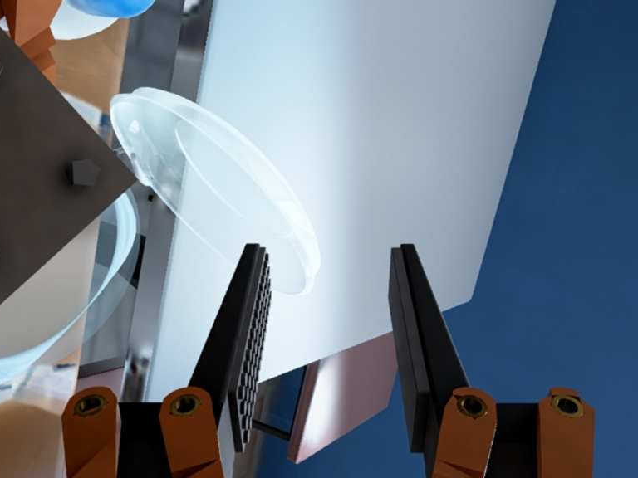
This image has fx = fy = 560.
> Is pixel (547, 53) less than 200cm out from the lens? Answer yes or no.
Yes
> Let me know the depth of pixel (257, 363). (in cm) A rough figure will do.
Roughly 15cm from the viewpoint.
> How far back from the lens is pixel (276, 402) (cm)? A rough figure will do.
Close to 170cm.
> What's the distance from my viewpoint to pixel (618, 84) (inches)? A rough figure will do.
Roughly 42in.
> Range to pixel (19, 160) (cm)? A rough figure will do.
The depth is 7cm.
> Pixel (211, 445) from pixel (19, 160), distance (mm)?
61mm
